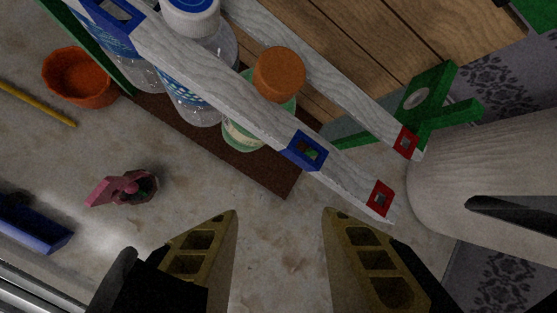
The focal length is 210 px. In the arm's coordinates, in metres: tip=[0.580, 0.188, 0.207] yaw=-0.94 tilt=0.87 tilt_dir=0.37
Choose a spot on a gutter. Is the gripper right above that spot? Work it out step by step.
Gutter: pixel (16, 219)
Where the gripper would land: (234, 189)
Gap right in the image ≈ -0.257 m
Gap up in the image ≈ -0.031 m
Image right, in the arm's axes = (cos(yaw), sin(yaw)) = (cos(-0.94), sin(-0.94)) = (0.590, -0.808)
Image up, in the arm's axes = (-sin(yaw), cos(yaw)) = (0.808, 0.590)
Move = gap right × image right + gap up × image up = -0.257 × (0.590, -0.808) + (-0.031) × (0.808, 0.590) = (-0.177, 0.189) m
Target = tip + move = (0.580, 0.188) + (-0.177, 0.189) = (0.403, 0.377) m
Distance to move = √((-0.177)² + 0.189²) = 0.259 m
Lined up (within 0.02 m)? 0.259 ≥ 0.02, so no
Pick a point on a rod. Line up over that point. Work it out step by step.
Rod: pixel (11, 89)
Where the gripper would land: (234, 189)
Gap right in the image ≈ -0.280 m
Gap up in the image ≈ 0.129 m
Image right, in the arm's axes = (cos(yaw), sin(yaw)) = (cos(-0.94), sin(-0.94)) = (0.590, -0.808)
Image up, in the arm's axes = (-sin(yaw), cos(yaw)) = (0.808, 0.590)
Move = gap right × image right + gap up × image up = -0.280 × (0.590, -0.808) + 0.129 × (0.808, 0.590) = (-0.061, 0.302) m
Target = tip + move = (0.580, 0.188) + (-0.061, 0.302) = (0.519, 0.490) m
Distance to move = √((-0.061)² + 0.302²) = 0.308 m
Lined up to begin with (within 0.02 m)? 0.308 ≥ 0.02, so no
